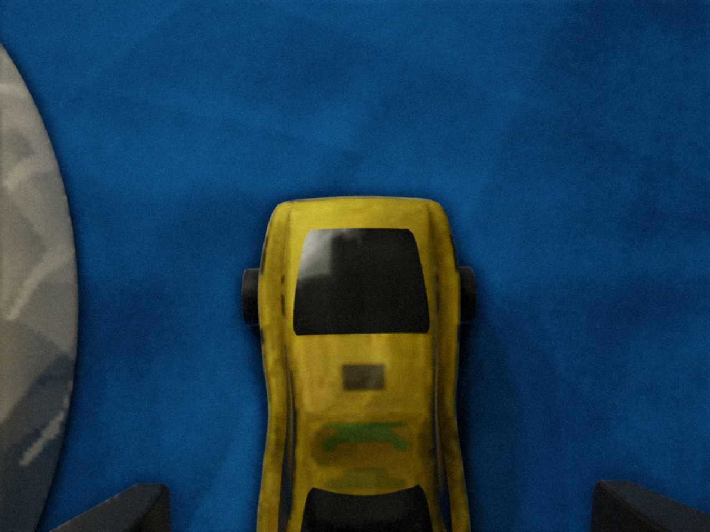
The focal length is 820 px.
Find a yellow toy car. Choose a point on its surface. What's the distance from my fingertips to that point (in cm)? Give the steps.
Where the fingertips would meet: pixel (382, 521), depth ≈ 10.8 cm
Yellow toy car: pixel (380, 312), depth ≈ 12.2 cm
Ahead = object depth − fingertip depth = 12.2 − 10.8 = 1.4 cm
Right of the fingertips ≈ 0.0 cm
Down from the fingertips ≈ -2.7 cm
Straight-line distance = √(ahead² + right² + down²) = √(1.4² + 0.0² + (-2.7)²) = 3.0 cm
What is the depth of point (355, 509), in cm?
11.7
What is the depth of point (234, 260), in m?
0.143
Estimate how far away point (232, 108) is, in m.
0.150
